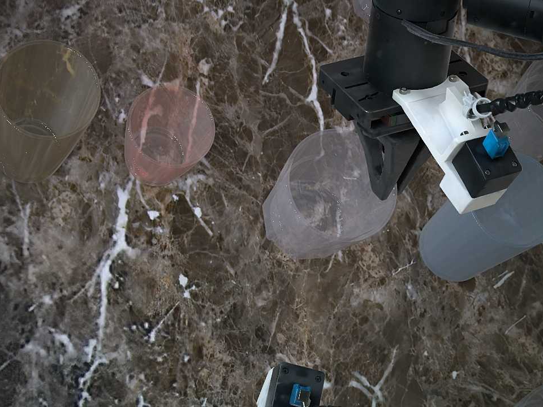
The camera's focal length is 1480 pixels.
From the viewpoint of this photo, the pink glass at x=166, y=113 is 1.3 m away.
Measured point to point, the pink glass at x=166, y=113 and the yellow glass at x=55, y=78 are 0.1 m apart.
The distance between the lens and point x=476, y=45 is 0.9 m.
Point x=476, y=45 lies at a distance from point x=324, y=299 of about 0.4 m.
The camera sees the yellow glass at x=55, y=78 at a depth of 1.2 m.
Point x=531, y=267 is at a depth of 1.4 m.
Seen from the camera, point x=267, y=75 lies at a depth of 1.3 m.
